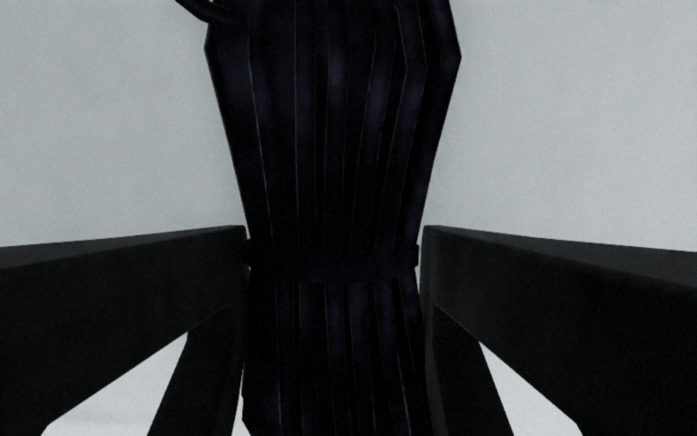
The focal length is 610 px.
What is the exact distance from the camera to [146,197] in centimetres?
12.2

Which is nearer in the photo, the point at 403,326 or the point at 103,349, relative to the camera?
the point at 103,349

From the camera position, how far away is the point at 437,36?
0.072 m

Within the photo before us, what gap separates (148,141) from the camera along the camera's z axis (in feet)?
0.386

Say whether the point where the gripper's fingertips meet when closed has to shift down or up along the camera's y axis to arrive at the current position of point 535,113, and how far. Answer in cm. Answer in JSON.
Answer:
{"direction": "up", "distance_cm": 2.7}

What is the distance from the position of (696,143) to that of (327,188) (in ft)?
0.266

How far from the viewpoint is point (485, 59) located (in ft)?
0.366

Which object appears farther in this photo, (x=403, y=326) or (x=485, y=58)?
(x=485, y=58)

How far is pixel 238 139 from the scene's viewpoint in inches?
3.13

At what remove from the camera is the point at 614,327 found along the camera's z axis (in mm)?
31

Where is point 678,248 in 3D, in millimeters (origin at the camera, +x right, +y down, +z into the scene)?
(68, 6, 126)

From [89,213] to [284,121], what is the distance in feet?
0.216

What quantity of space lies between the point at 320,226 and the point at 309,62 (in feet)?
0.072

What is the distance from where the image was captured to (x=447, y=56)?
7.1cm

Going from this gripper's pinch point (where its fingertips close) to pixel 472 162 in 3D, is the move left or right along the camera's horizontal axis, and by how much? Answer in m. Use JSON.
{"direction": "right", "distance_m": 0.026}

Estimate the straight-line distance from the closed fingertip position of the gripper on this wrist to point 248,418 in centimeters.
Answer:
2.8

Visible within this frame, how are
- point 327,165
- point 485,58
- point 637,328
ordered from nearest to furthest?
point 637,328 → point 327,165 → point 485,58

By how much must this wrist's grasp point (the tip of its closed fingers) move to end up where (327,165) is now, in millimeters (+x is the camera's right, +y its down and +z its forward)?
(-1, -14, -18)

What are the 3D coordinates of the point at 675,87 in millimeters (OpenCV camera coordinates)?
(61, -24, 113)

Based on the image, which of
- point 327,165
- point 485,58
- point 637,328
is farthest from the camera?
point 485,58

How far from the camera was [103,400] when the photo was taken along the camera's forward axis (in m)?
0.141

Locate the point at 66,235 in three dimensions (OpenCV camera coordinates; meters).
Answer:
(-0.058, 0.004, 0.125)

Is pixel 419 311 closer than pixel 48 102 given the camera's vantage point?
Yes

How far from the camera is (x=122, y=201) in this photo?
122 millimetres

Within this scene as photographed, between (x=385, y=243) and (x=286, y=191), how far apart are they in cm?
1.5

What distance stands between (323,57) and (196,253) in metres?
0.027
